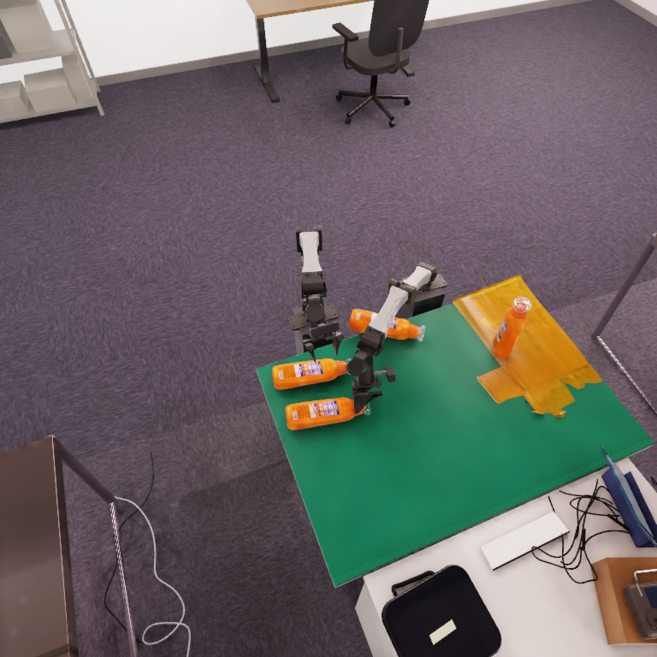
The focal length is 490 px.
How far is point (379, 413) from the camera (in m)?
1.77
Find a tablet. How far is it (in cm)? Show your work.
Location: (630, 496)
Edge pixels: (602, 447), (652, 547)
Size in pixels = sqrt((652 - 602)**2 + (547 - 447)**2) = 112 px
True size ~ 33.1 cm
Depth = focal length * true size / size in pixels = 490 * 33.1 / 112 = 144.8 cm
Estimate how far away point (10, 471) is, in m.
1.62
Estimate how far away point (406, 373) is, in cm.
186.4
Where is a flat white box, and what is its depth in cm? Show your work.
Location: (536, 530)
Edge pixels: (485, 559), (561, 521)
Size in pixels = sqrt((561 - 485)**2 + (559 - 521)**2) = 85 px
True size ~ 27.8 cm
Depth = focal length * true size / size in pixels = 490 * 27.8 / 85 = 160.3 cm
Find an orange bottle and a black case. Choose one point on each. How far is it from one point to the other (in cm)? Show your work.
Orange bottle: pixel (292, 374), depth ~ 178.5 cm
Black case: pixel (411, 618), depth ~ 133.0 cm
Offset in the image plane ~ 71.2 cm
Depth offset = 178.5 - 133.0 = 45.5 cm
Distance = sqrt(offset in the image plane**2 + depth offset**2) = sqrt(71.2**2 + 45.5**2) = 84.5 cm
